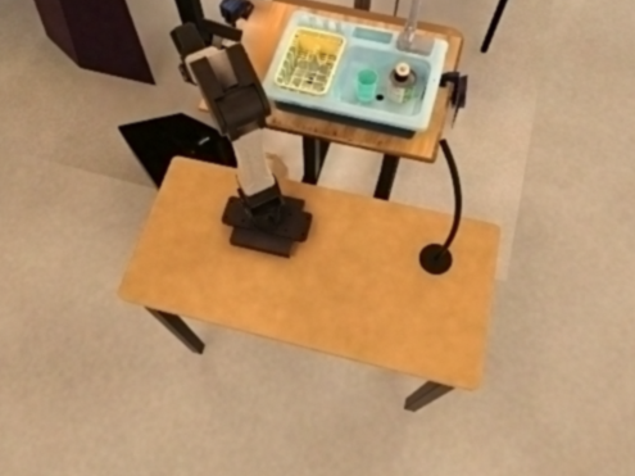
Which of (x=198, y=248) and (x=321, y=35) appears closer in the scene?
(x=198, y=248)

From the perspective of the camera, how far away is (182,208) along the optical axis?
125.7 cm

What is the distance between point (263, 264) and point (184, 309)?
7.90 inches

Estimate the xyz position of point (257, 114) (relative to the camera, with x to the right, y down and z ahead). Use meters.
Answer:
(-0.098, -0.200, 0.867)

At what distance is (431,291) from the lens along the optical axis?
1176 millimetres

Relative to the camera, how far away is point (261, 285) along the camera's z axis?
46.51 inches

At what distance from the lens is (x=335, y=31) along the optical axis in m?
1.313

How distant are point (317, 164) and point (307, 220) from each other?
2.491ft

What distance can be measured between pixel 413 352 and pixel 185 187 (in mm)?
649

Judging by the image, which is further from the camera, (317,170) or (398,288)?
(317,170)

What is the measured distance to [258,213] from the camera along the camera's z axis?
3.707 feet

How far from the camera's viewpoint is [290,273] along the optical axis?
3.911ft

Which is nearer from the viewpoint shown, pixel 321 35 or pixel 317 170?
pixel 321 35

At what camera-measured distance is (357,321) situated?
1.150m

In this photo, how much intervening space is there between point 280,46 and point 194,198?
424mm

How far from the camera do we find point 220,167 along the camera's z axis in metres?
1.301

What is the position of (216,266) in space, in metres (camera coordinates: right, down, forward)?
(-0.229, 0.064, 1.199)
